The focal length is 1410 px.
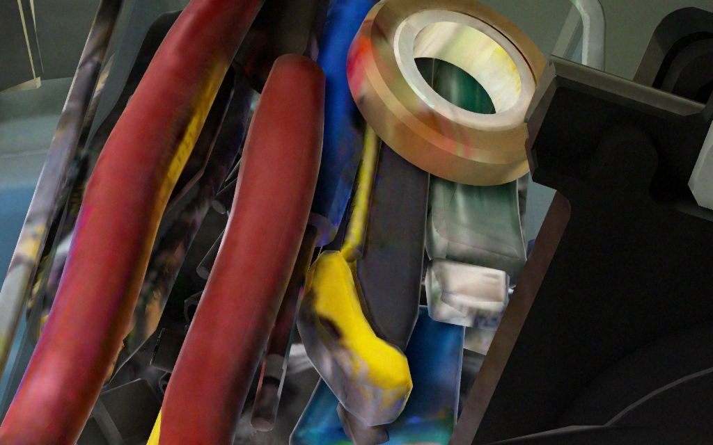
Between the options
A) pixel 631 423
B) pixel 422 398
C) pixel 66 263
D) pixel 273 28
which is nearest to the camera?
pixel 631 423

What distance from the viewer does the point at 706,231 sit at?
16.2cm

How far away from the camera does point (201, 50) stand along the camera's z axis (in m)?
0.291

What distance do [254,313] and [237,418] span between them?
22 millimetres

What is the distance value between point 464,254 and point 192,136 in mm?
65

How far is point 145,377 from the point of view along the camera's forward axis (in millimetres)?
302

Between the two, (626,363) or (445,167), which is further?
(445,167)

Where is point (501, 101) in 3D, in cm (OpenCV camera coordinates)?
(3.4, -2.8, 32.9)

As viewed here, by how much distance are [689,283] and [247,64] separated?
0.165 metres

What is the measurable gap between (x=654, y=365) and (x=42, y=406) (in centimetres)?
11.3

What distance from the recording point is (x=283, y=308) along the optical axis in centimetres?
28.5

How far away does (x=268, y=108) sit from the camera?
0.297 metres

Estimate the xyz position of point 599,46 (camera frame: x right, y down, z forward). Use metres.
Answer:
(0.056, -0.040, 0.325)

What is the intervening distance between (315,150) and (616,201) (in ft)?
0.460

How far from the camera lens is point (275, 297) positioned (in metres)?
0.270

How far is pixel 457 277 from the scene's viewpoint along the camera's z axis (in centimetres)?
29.9

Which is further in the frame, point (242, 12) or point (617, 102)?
point (242, 12)

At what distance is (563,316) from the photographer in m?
0.167

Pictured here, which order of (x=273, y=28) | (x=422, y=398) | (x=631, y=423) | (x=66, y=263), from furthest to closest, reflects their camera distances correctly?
1. (x=273, y=28)
2. (x=422, y=398)
3. (x=66, y=263)
4. (x=631, y=423)

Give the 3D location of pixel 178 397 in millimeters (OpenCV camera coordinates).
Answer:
(-31, 31, 248)

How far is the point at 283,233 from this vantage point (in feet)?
0.910

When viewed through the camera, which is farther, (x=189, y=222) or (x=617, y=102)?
(x=189, y=222)
